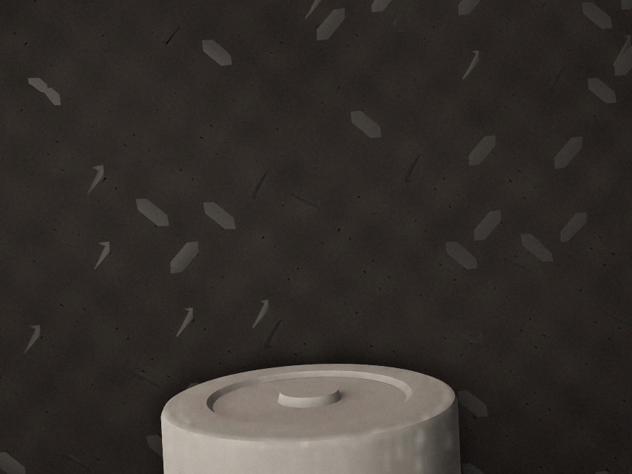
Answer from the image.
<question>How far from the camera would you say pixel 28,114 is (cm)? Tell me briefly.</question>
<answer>Close to 10.9 cm.</answer>
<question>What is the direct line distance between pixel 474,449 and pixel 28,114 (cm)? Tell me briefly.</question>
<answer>About 8.8 cm.</answer>
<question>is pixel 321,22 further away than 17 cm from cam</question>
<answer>no</answer>
